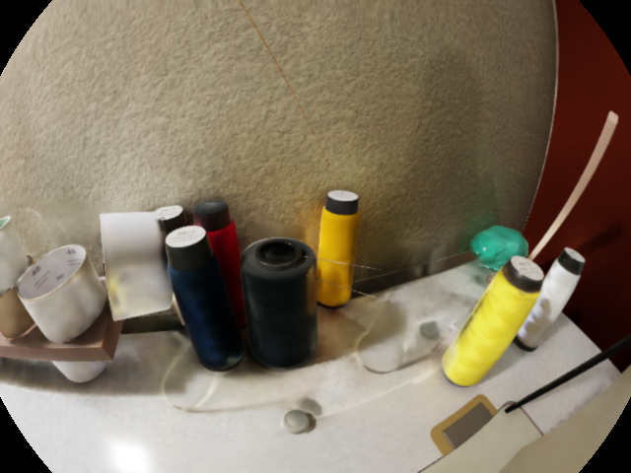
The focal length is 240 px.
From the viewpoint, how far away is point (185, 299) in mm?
148

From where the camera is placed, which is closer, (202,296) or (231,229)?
(202,296)

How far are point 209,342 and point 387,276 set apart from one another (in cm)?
24.6

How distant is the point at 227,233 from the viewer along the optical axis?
0.187 m

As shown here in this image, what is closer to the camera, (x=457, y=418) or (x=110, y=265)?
(x=110, y=265)

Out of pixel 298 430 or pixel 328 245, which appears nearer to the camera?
pixel 298 430

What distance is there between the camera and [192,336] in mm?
168

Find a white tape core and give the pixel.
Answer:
(60,274)

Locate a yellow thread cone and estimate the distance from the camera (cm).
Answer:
[517,296], 12.3 cm

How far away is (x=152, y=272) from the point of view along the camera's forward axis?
138 millimetres

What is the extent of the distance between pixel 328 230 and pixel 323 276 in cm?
5.5

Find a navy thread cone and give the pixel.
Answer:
(200, 264)

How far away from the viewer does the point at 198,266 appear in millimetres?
144

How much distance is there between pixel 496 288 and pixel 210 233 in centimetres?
22.1

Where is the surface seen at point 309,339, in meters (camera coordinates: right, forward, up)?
(-0.005, 0.194, -0.087)

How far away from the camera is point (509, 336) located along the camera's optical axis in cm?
13.4

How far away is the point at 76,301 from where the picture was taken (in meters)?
0.118

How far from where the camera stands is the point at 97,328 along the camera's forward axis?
0.425 feet

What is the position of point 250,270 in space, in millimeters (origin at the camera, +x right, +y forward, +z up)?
(-43, 159, -23)

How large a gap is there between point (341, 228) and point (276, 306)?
9.8cm

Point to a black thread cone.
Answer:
(291,325)
